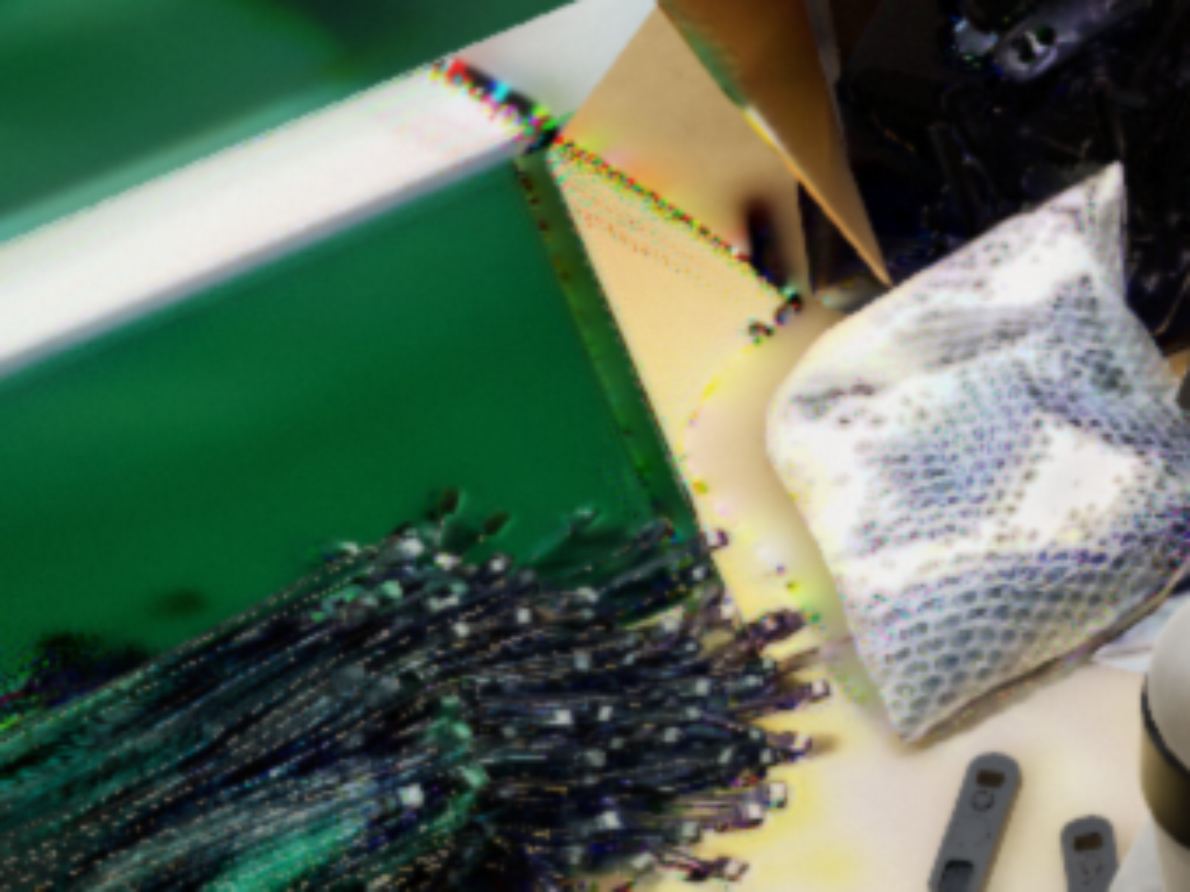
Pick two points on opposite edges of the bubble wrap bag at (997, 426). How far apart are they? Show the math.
Real size: about 22.1 cm
Endpoints: (920, 271), (1104, 639)
Apparent size = sqrt((1104 - 920)^2 + (639 - 271)^2) = 411 px
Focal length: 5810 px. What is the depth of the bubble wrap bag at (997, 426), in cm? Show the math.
Depth = focal length * real size / apparent size = 5810 * 22.1 / 411 = 312.4 cm
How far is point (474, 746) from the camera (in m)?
2.914
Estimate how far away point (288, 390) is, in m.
3.235
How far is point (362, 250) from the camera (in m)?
3.297
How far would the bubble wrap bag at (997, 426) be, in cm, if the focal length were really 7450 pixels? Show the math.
Depth = focal length * real size / apparent size = 7450 * 22.1 / 411 = 400.6 cm
